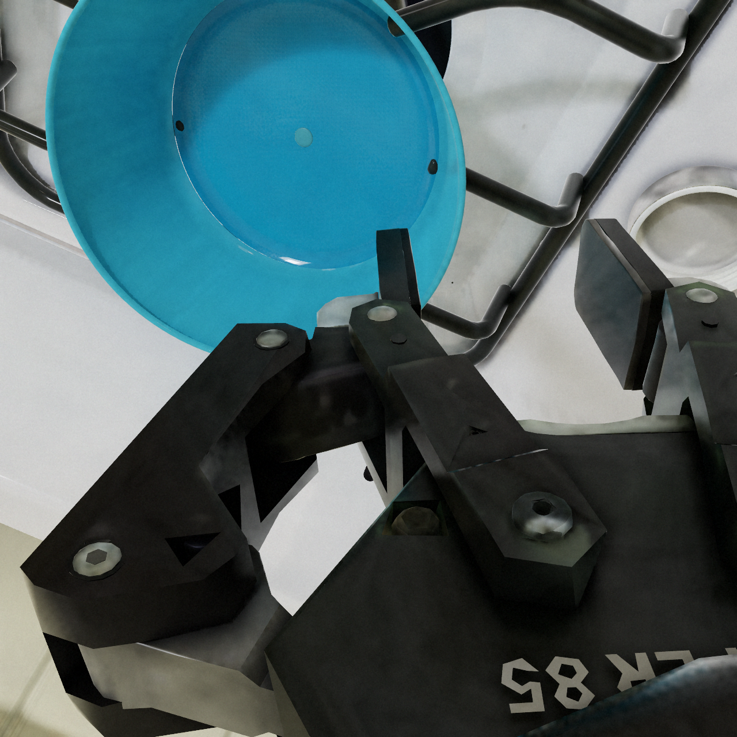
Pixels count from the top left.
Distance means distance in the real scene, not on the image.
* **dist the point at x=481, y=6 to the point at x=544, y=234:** 10.5 centimetres
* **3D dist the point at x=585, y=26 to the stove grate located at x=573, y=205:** 6.1 centimetres
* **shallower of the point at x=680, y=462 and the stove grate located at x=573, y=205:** the point at x=680, y=462
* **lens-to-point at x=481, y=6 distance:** 19.7 centimetres
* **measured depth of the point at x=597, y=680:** 6.9 centimetres
